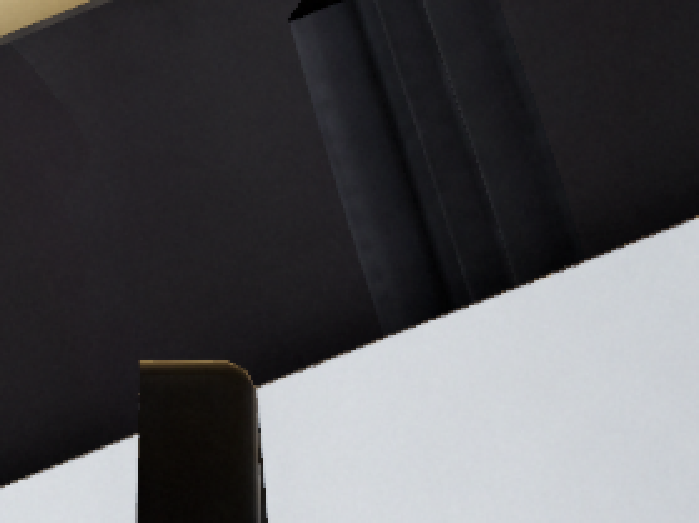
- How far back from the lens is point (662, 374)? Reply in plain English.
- The depth at point (662, 374) is 131 millimetres.
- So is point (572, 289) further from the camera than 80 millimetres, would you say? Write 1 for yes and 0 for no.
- 1
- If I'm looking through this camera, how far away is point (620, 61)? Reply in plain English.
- Along the camera's viewing axis, point (620, 61) is 143 millimetres out.
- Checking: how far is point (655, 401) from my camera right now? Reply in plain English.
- The distance from the camera to point (655, 401) is 132 millimetres.
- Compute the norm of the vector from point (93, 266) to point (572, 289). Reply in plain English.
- The distance of point (93, 266) from point (572, 289) is about 53 millimetres.
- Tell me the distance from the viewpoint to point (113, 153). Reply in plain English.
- Point (113, 153) is at a depth of 159 millimetres.
